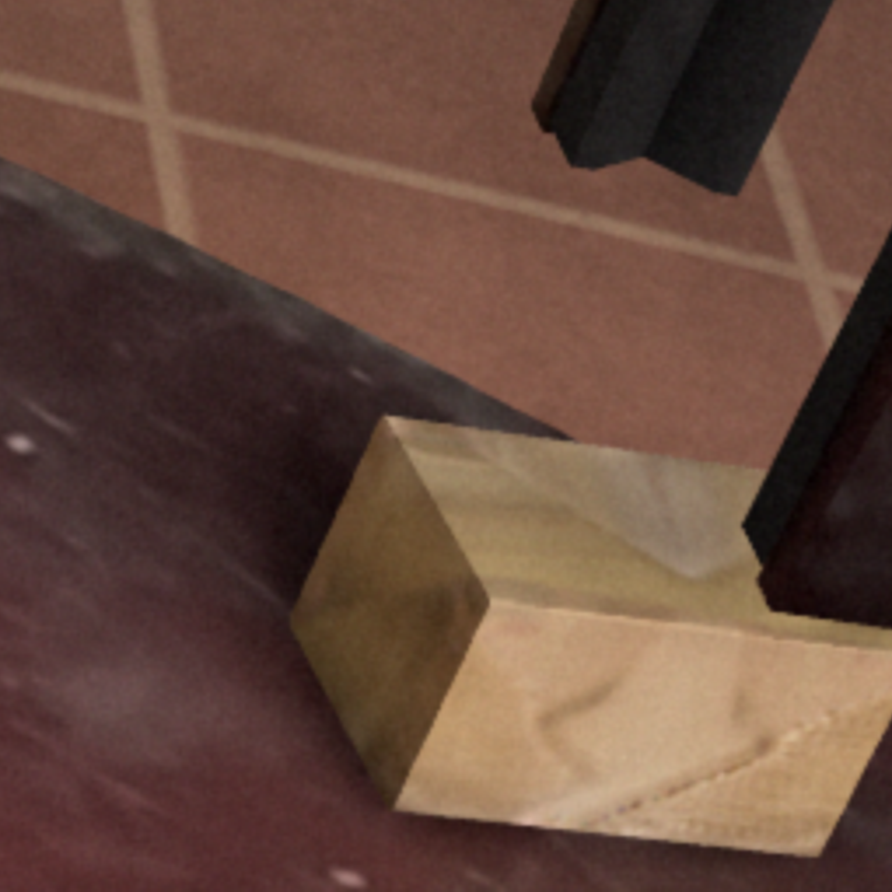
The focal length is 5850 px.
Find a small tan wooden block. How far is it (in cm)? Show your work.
Position in the image: (533, 575)
Edge pixels: (577, 832), (631, 452)
Apparent size = √((631 - 577)² + (832 - 452)²) = 384 px
Actual size ≈ 4.0 cm
Distance = focal length · actual size / apparent size = 5850 · 4.0 / 384 = 60.9 cm
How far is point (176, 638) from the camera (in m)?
0.607
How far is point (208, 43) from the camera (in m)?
2.362
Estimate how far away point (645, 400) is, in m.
2.267
